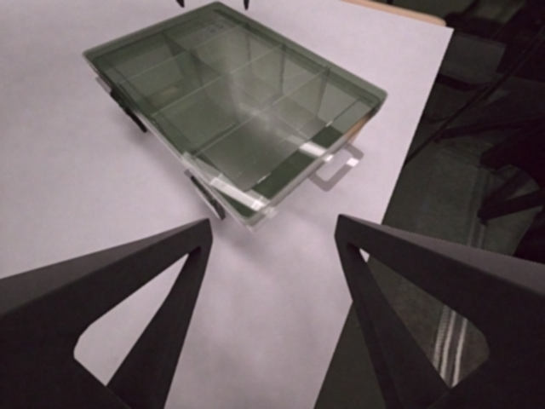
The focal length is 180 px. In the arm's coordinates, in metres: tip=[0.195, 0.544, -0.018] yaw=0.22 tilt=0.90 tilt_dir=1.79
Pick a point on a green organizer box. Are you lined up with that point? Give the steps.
Green organizer box: at (241, 77)
Going straight down, the gripper lands at: (272, 242)
Gap right in the picture: about -0.023 m
Gap up in the picture: about 0.110 m
Picture right, in the arm's axes = (cos(yaw), sin(yaw)) = (cos(0.22), sin(0.22)) = (0.976, 0.218)
Picture up, in the arm's axes = (-sin(yaw), cos(yaw)) = (-0.218, 0.976)
Move = gap right * picture right + gap up * picture up = -0.023 * (0.976, 0.218) + 0.110 * (-0.218, 0.976) = (-0.046, 0.102) m
Target = tip + move = (0.195, 0.544) + (-0.046, 0.102) = (0.149, 0.646) m
Distance to move = sqrt((-0.046)^2 + 0.102^2) = 0.112 m
Lined up (within 0.02 m)? 0.112 >= 0.02, so no
